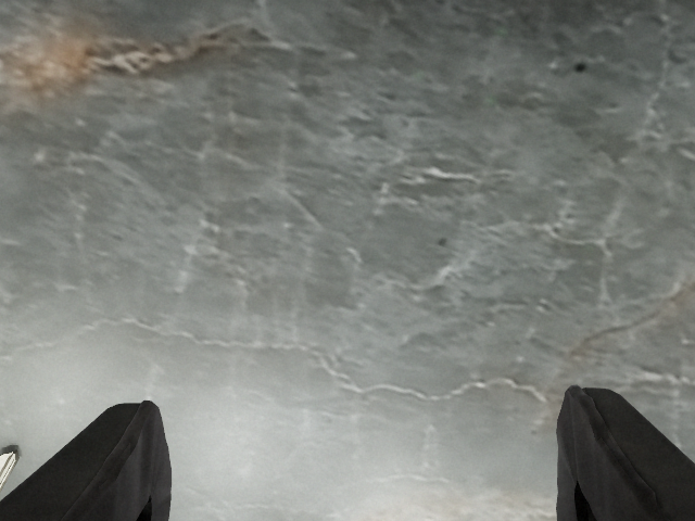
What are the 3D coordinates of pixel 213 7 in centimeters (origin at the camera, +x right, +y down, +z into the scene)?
(-2.3, -4.3, 14.1)

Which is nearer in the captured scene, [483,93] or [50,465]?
[50,465]

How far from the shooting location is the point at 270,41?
14.4cm

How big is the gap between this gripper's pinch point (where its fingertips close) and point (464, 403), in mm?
72

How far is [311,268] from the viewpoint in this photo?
0.517 feet

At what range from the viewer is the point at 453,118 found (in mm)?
149

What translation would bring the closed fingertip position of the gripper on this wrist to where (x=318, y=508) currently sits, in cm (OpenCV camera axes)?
(-0.7, 3.0, 7.6)

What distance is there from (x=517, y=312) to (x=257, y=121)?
6.1 cm

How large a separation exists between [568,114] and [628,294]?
3.8cm

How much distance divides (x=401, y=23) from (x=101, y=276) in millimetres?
72

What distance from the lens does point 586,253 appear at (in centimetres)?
15.8

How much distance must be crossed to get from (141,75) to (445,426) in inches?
3.53

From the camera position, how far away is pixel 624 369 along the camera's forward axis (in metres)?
0.17

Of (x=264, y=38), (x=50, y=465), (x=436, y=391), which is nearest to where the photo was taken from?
(x=50, y=465)

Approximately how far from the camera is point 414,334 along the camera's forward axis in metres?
0.16

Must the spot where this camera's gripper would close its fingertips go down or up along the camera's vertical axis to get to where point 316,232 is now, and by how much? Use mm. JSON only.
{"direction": "up", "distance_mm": 28}

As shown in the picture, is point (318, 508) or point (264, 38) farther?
point (318, 508)

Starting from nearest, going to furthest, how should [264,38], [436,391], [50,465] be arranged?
1. [50,465]
2. [264,38]
3. [436,391]

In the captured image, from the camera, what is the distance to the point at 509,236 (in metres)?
0.16

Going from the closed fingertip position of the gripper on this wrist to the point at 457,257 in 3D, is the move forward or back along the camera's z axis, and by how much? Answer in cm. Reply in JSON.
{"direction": "forward", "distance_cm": 5.7}

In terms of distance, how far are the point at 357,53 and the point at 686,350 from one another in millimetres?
87

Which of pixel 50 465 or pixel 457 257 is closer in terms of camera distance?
pixel 50 465

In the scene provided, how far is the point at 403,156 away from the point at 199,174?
3.7 cm

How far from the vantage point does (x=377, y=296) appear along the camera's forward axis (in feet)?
0.52

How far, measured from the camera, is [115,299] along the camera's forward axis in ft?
0.52

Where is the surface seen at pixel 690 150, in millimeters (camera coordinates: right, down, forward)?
(62, -20, 151)

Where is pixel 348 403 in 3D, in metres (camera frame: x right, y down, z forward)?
(0.000, 0.029, 0.168)
